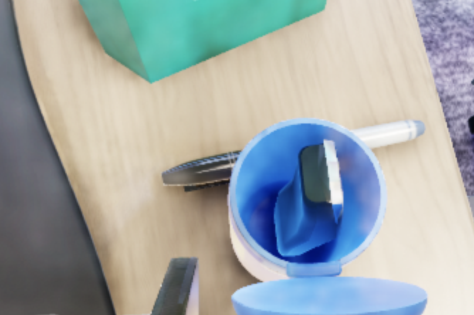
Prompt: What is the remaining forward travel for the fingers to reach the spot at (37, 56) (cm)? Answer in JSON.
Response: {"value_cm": 15.9}

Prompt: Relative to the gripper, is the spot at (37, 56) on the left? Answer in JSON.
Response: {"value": true}

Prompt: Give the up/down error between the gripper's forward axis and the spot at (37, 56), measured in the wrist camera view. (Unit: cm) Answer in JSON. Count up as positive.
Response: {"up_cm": 4.8}

